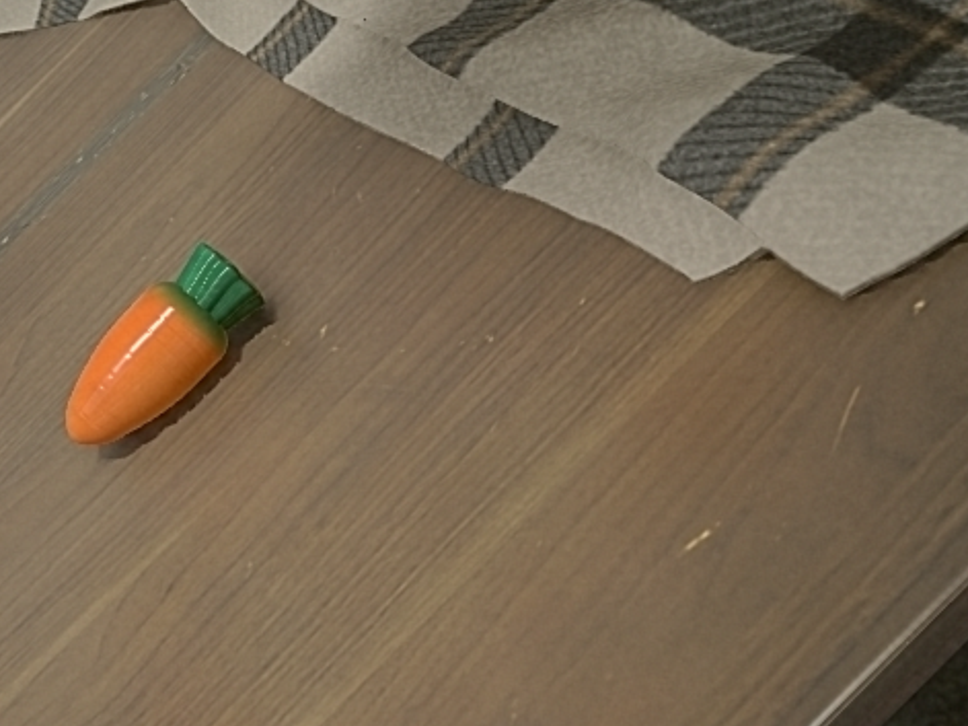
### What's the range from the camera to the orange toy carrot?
49.5 centimetres

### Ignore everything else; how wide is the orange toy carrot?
3.9 centimetres

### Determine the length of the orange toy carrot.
9.1 centimetres

